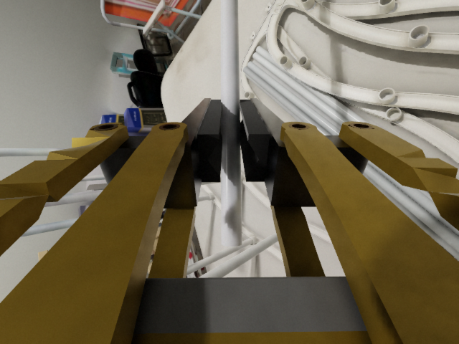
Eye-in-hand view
Along the line the hand is pointing, how far ahead of the fingertips does the white pole at column 296, row 102 lie?
=> approximately 19.3cm
How far left or right should I steer the arm to line up with the white pole at column 296, row 102?
=> right: 10.9cm
